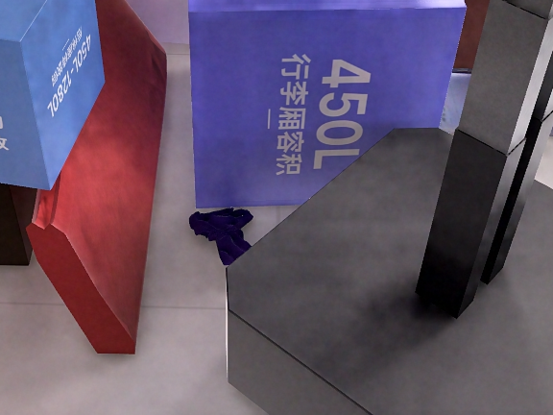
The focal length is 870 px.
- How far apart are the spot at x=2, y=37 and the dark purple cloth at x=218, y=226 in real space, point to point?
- 0.69 meters
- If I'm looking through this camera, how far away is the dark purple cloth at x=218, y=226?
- 1.79 meters
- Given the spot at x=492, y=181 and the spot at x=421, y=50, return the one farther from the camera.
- the spot at x=421, y=50
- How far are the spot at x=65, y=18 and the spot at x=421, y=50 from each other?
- 0.65 meters
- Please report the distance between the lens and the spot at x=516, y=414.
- 1.27 meters
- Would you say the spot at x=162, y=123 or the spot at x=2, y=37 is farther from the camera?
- the spot at x=162, y=123
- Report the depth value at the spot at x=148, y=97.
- 1.98 meters
